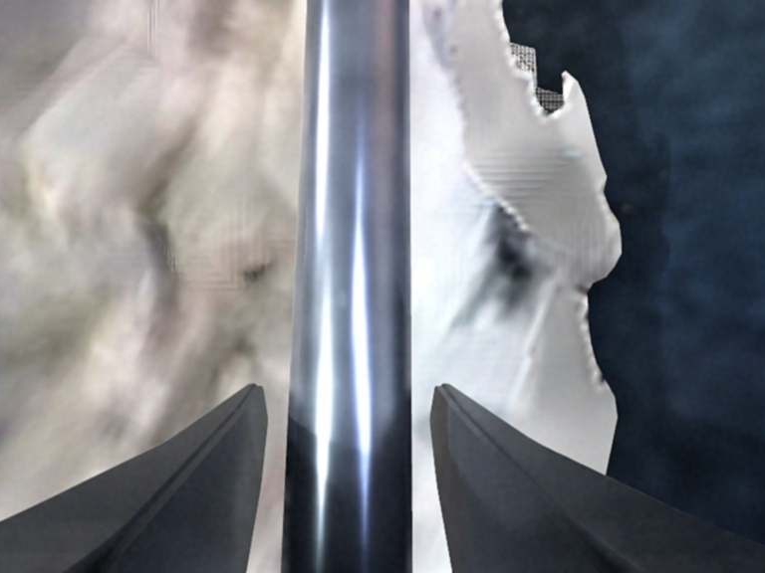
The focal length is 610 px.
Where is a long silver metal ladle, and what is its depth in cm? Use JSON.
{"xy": [367, 435], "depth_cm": 8.9}
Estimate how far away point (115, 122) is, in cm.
15.5
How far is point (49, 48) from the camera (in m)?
0.17
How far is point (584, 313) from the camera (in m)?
0.16
